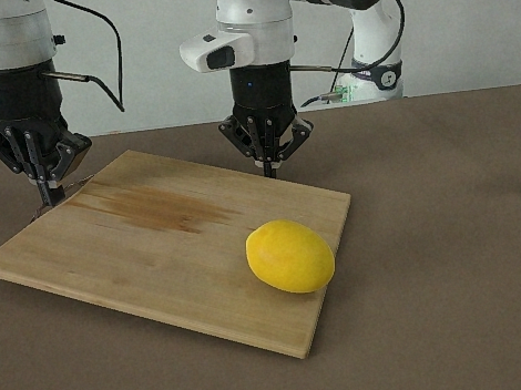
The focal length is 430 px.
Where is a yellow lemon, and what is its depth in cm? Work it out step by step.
Position in the image: (278, 248)
Edges: (248, 236), (331, 277)
Apparent size = √((331 − 248)² + (277 − 236)²) = 93 px
Physical size ≈ 8.9 cm
Depth = focal length × physical size ÷ apparent size = 430 × 8.9 ÷ 93 = 41.2 cm
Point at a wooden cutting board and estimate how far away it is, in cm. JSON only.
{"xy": [191, 218], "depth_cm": 49.5}
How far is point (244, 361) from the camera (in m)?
0.364
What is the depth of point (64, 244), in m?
0.443
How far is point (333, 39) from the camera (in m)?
1.431
